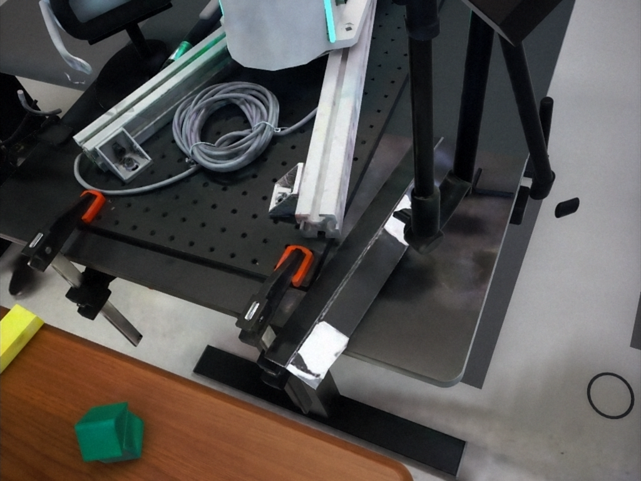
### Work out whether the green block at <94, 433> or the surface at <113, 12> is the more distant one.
surface at <113, 12>

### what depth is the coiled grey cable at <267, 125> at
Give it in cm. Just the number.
62.4

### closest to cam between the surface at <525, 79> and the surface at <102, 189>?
surface at <525, 79>

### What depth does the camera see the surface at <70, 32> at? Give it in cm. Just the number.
67.5

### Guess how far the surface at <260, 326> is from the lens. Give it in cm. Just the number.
48.6

